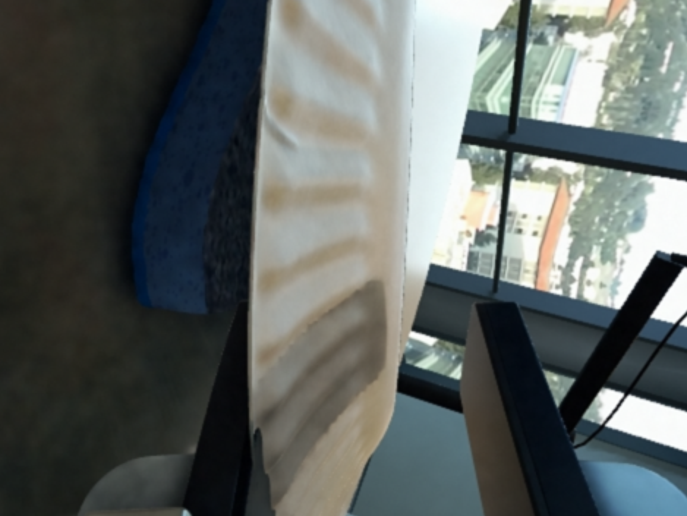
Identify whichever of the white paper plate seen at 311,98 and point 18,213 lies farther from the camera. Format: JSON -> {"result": "point 18,213"}
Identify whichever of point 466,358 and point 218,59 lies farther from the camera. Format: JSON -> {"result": "point 218,59"}
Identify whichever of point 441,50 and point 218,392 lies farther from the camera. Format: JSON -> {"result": "point 441,50"}
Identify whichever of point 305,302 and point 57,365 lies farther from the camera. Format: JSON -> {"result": "point 57,365"}
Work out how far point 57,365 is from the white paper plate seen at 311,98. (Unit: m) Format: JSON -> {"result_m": 0.107}
